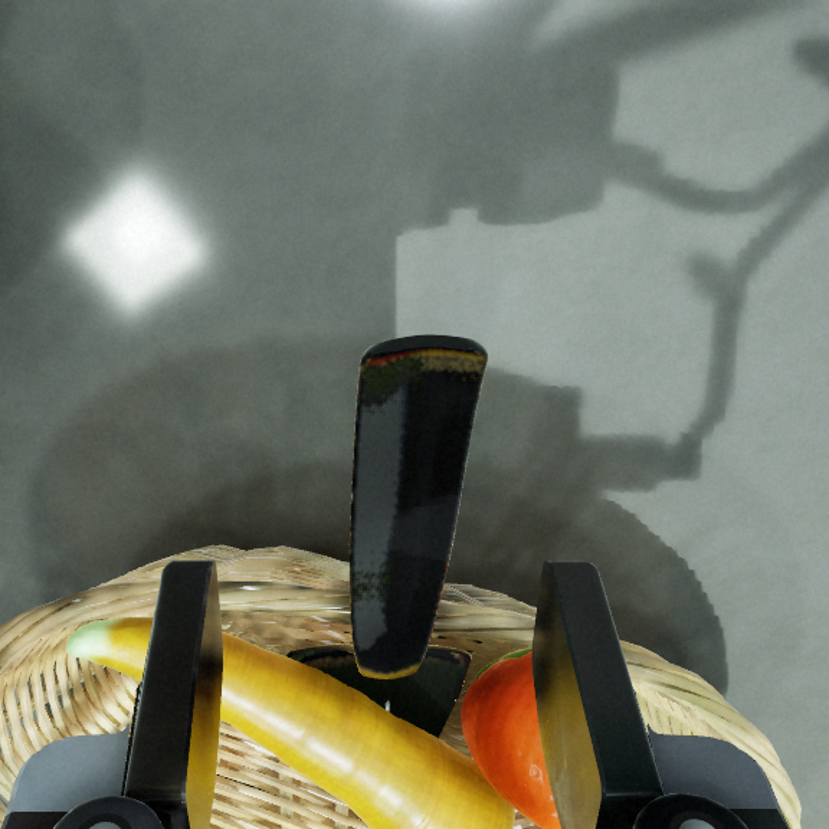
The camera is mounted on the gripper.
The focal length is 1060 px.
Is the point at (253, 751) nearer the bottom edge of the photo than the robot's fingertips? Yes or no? Yes.
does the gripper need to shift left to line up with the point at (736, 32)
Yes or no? no
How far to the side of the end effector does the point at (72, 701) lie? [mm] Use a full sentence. Centering the tool tip on the point at (72, 701) calls for a sideways translation of 80mm to the left.
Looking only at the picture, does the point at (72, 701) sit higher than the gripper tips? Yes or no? No.
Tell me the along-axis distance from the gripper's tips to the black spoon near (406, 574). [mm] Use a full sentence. The axial distance from the jaws to the black spoon near (406, 574) is 48mm.
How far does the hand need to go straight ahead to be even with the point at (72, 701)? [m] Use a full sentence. Looking down the gripper's axis, the fingertips are behind the point at (72, 701) by 0.095m.
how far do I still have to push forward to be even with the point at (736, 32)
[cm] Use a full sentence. Counting only the direction the gripper points, the point at (736, 32) is ahead of the jaw tips by 12.5cm.
